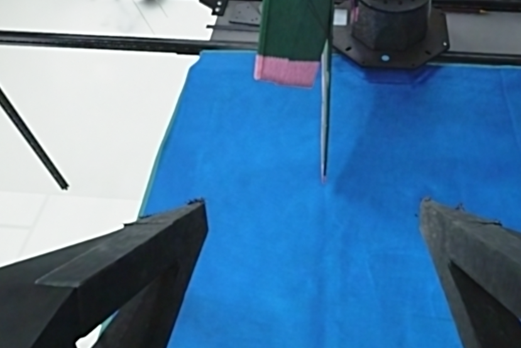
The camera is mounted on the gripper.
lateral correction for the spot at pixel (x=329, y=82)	Right
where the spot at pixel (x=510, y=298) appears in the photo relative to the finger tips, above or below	Below
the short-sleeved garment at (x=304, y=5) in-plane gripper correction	0.7 cm to the left and 2.9 cm up
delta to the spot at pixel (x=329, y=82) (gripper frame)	1.4 cm to the right, 6.2 cm down and 30.3 cm forward
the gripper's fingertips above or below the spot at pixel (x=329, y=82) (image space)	Below
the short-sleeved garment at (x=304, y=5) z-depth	30.6 cm
